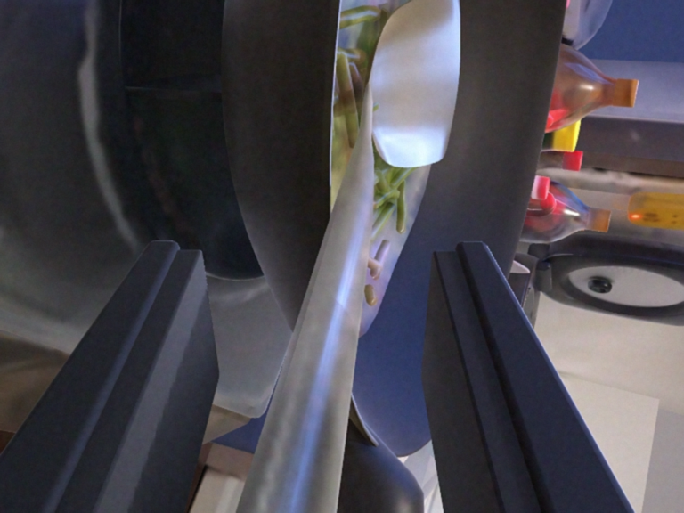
What would it take, sideways and vertically, for the arm to point at point (242, 49) (centimeters)? -> left 2.6; up 1.2
Is the pointing axis of your fingers within 3cm of the steel spatula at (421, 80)? Yes or no? -> No
My fingers vs point (285, 181): how far apart, left to right (centimeters)? -> left 1.2
Side of point (54, 212) with respect to the end effector: left or right? -> left
